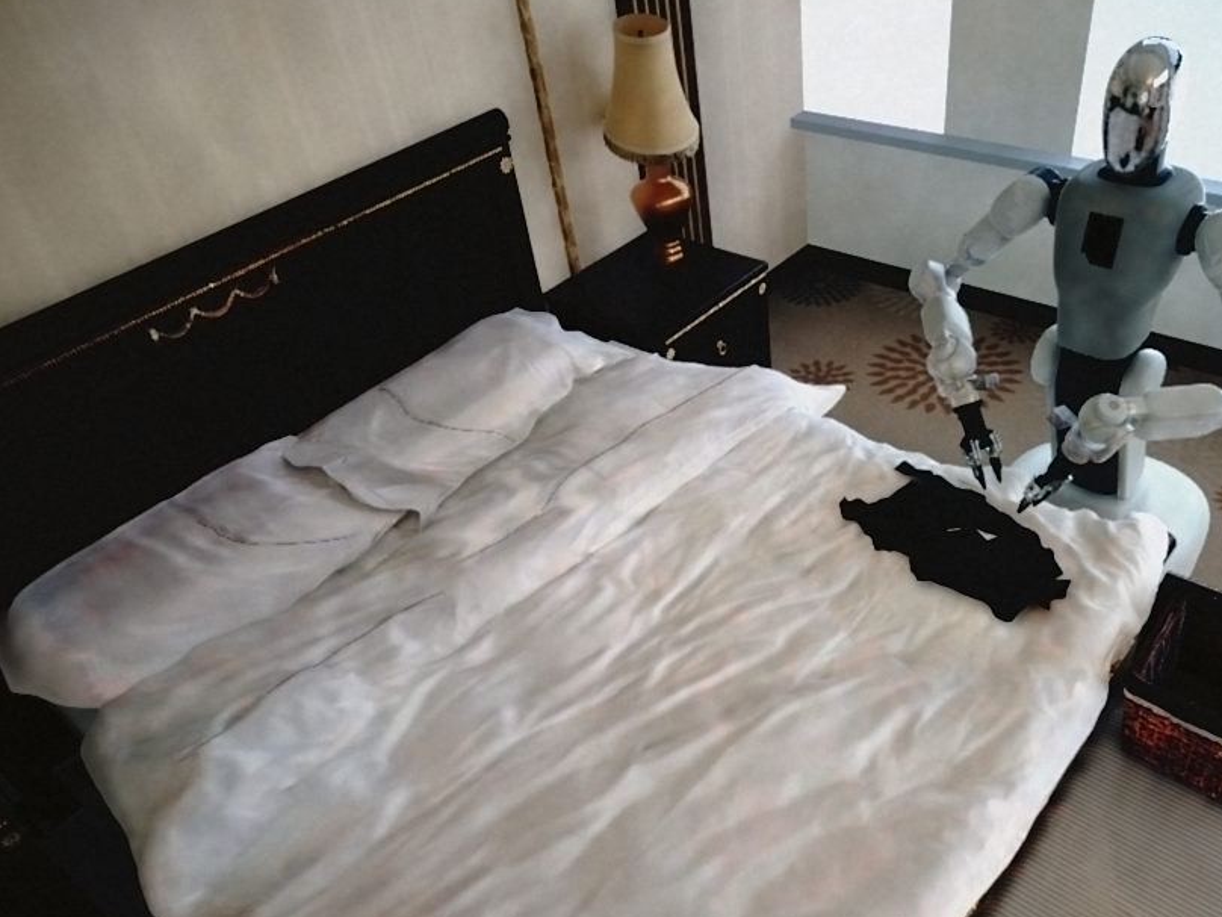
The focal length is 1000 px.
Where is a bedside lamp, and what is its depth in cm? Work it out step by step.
Position in the image: (660, 114)
Opposite edges: (603, 139), (698, 139)
Apparent size = 698 - 603 = 95 px
True size ≈ 30.4 cm
Distance from the camera = focal length * true size / apparent size = 1000 * 30.4 / 95 = 320.0 cm
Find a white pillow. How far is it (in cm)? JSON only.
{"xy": [289, 539], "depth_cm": 237.2}
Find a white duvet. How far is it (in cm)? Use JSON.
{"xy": [747, 805], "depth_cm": 175.6}
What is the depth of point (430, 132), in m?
2.79
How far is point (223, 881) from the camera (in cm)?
179.2
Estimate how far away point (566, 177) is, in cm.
324.1
